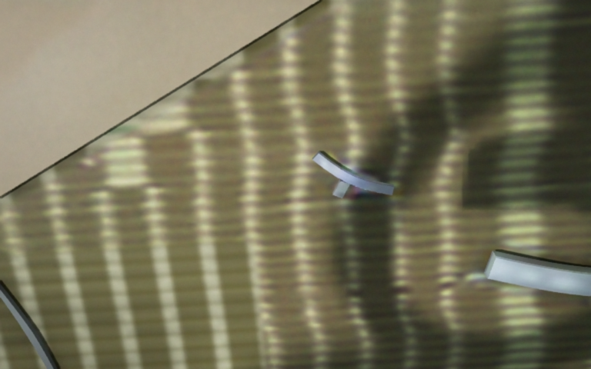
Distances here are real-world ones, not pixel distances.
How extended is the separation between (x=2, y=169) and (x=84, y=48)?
0.192 feet

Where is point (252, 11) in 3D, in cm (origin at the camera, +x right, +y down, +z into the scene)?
(-1.5, -6.2, 24.9)

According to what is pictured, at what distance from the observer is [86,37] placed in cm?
25.2

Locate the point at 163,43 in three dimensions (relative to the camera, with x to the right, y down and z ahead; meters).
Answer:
(-0.048, -0.051, 0.252)

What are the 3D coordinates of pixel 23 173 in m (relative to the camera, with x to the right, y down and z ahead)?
(-0.105, -0.004, 0.269)

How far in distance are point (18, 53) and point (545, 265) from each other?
8.61 inches

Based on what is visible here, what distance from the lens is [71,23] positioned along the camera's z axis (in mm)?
250

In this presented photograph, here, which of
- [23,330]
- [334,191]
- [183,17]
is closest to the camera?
[183,17]

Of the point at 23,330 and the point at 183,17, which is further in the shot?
the point at 23,330

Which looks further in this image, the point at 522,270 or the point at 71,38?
the point at 522,270

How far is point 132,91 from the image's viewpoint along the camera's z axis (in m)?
0.26

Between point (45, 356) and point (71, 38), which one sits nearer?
point (71, 38)

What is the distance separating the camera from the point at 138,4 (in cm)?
24.8

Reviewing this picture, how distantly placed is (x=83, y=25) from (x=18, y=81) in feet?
0.11

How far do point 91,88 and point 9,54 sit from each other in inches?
1.23

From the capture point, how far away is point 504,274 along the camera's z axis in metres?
0.28

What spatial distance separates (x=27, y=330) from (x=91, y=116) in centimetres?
10.1

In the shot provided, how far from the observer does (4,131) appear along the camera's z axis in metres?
0.26

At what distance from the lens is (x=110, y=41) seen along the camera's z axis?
0.828 ft

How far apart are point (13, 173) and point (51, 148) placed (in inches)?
0.73

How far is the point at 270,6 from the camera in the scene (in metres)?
0.25

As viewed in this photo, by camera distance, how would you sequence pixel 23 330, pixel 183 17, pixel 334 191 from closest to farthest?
pixel 183 17 → pixel 334 191 → pixel 23 330

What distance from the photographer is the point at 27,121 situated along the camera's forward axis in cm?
26.2
